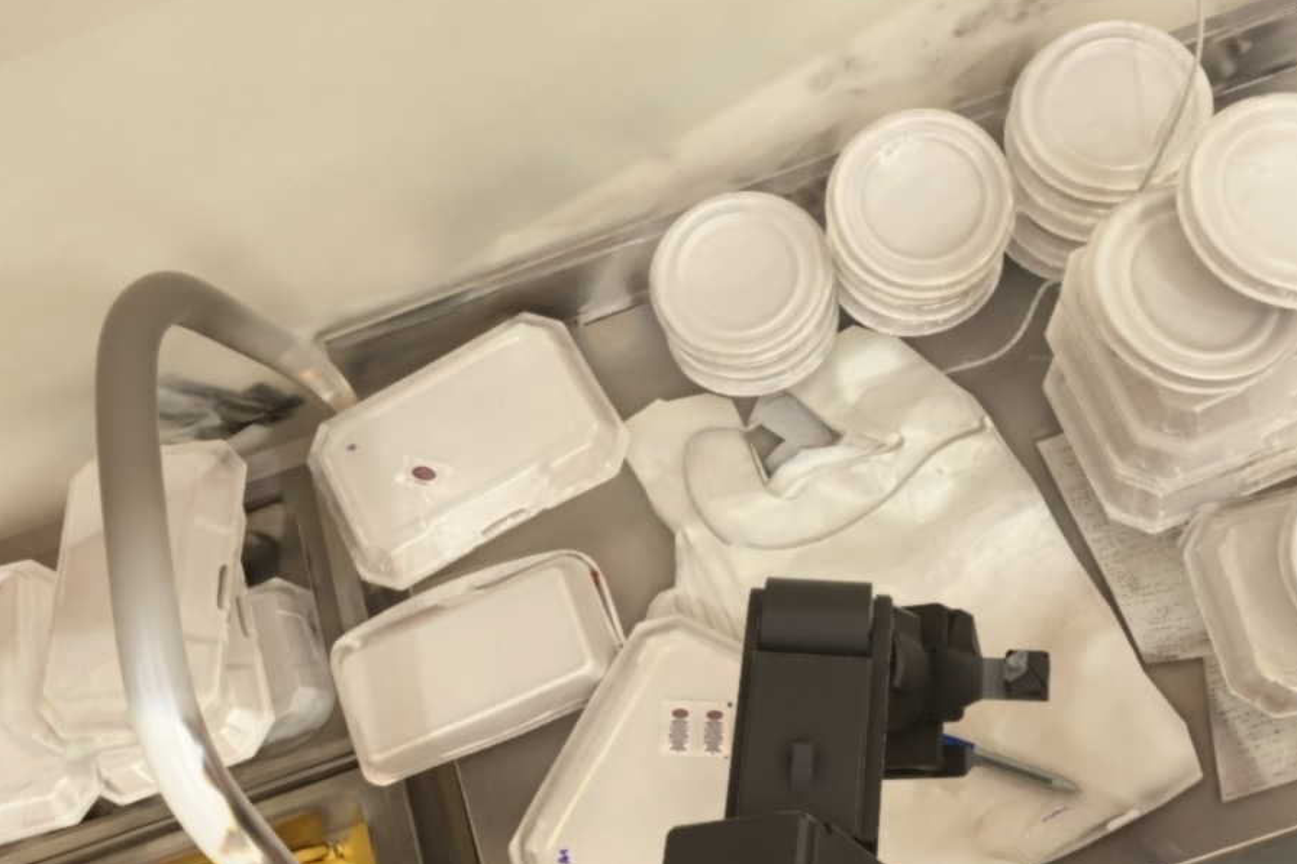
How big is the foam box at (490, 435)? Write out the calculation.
Real size ~ 22.9 cm
Endpoints: (335, 519), (595, 379)
Size in pixels = sqrt((595 - 335)**2 + (519 - 379)**2) = 295 px
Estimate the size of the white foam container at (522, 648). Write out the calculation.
Real size ~ 21.2 cm
Endpoints: (343, 711), (614, 609)
Size in pixels = sqrt((614 - 343)**2 + (711 - 609)**2) = 290 px
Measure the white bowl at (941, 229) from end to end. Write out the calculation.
Real size ~ 13.6 cm
Endpoints: (920, 109), (920, 298)
Size in pixels = 298 - 109 = 189 px
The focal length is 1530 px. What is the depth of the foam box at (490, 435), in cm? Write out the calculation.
Distance = focal length * real size / size in pixels = 1530 * 22.9 / 295 = 118.8 cm
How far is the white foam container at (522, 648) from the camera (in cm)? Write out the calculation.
Distance = focal length * real size / size in pixels = 1530 * 21.2 / 290 = 111.8 cm
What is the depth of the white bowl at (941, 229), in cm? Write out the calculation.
Distance = focal length * real size / size in pixels = 1530 * 13.6 / 189 = 110.1 cm
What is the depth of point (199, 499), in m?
1.14
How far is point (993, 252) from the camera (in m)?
1.10
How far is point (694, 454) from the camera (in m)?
1.19
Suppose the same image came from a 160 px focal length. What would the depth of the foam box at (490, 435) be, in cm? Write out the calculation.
Distance = focal length * real size / size in pixels = 160 * 22.9 / 295 = 12.4 cm
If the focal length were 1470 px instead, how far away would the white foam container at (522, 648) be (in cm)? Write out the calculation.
Distance = focal length * real size / size in pixels = 1470 * 21.2 / 290 = 107.5 cm
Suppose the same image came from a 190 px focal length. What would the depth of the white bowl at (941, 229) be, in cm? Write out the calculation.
Distance = focal length * real size / size in pixels = 190 * 13.6 / 189 = 13.7 cm
